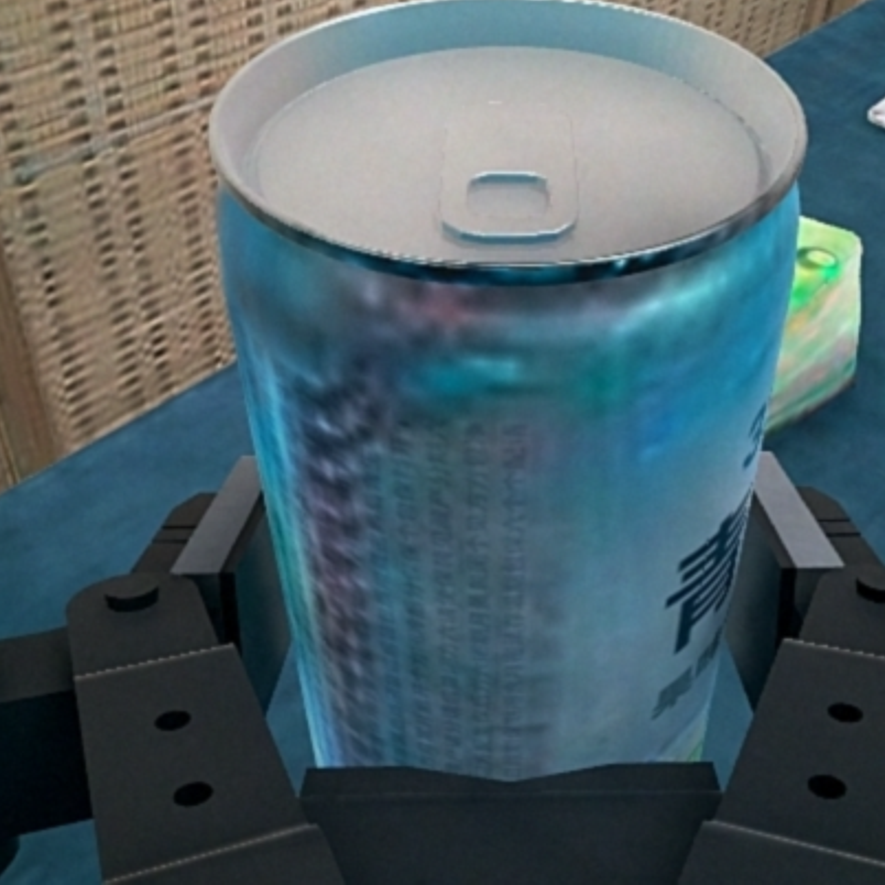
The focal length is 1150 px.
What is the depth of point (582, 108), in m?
0.113
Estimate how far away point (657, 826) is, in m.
0.079
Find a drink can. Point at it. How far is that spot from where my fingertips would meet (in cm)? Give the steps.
Where the fingertips would meet: pixel (508, 529), depth ≈ 15.2 cm
Drink can: pixel (450, 573), depth ≈ 10.4 cm
Forward = object depth - fingertip depth = 10.4 - 15.2 = -4.8 cm
Right of the fingertips ≈ -0.4 cm
Down from the fingertips ≈ -0.1 cm
Total distance = √(forward² + right² + down²) = √((-4.8)² + (-0.4)² + (-0.1)²) = 4.8 cm
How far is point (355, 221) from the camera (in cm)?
9.7
